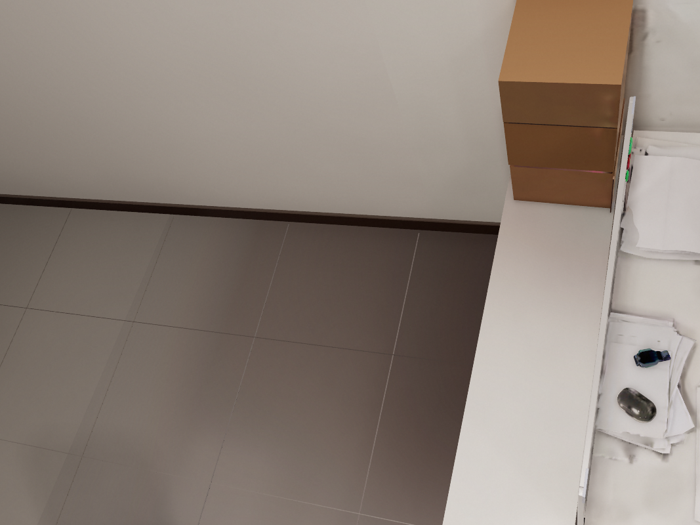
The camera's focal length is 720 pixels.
Let me know the depth of the cardboard box at <543, 150>. I need it in feet.
Answer: about 6.3 feet
what is distance of the smartwatch at <653, 356> to the camera
I need it in feet.
Answer: about 5.8 feet
I'm trying to figure out if point <660, 203> or point <384, 438> is closer to the camera. Which?
Answer: point <660, 203>
which of point <644, 376> and point <391, 346> does the camera see from farther away
Answer: point <391, 346>
What depth does the camera see point <427, 274> at? I need it in feet.
Answer: about 9.6 feet
